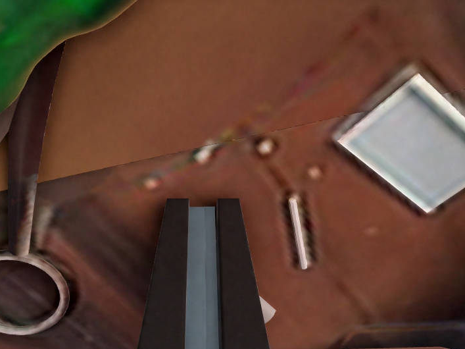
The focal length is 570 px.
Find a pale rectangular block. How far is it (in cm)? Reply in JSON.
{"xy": [451, 149], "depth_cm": 9.9}
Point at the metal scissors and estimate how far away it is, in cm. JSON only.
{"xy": [22, 143], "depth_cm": 9.6}
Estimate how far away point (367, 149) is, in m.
0.10
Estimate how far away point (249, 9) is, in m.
0.09
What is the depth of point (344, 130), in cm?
10.1
